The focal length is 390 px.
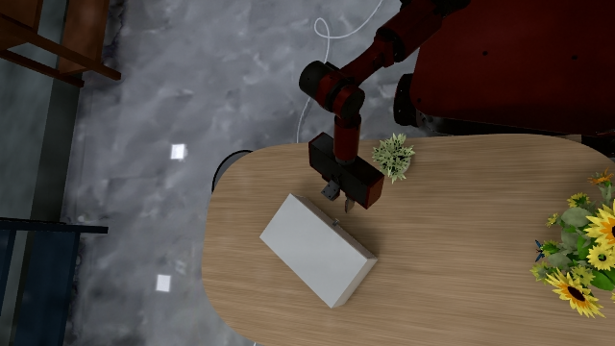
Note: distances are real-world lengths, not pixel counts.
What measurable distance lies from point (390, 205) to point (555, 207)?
1.077 feet

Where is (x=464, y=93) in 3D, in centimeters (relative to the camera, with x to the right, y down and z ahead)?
(40.8, -20.6, 101.4)

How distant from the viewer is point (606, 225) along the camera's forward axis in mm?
615

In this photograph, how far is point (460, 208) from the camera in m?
0.845

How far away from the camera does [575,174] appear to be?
764 millimetres

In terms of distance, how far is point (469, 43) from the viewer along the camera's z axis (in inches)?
40.58

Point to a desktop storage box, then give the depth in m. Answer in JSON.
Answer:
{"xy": [296, 235], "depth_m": 0.918}

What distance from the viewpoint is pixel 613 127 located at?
2.821 ft

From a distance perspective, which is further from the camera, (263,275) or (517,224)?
(263,275)

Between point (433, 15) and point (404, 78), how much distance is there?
622 millimetres

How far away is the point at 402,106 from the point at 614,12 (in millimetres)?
584

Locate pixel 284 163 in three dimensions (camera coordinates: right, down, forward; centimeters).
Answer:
(-6.1, -2.5, 106.1)

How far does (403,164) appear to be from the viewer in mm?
856

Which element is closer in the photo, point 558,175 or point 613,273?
point 613,273

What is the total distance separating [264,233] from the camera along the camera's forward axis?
957mm

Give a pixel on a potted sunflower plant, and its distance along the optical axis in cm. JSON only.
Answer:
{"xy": [598, 259], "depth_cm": 61.8}

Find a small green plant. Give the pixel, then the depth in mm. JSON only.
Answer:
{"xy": [389, 160], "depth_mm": 863}

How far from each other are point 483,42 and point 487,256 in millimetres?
557

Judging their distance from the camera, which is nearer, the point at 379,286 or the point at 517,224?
the point at 517,224

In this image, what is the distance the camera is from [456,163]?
864mm
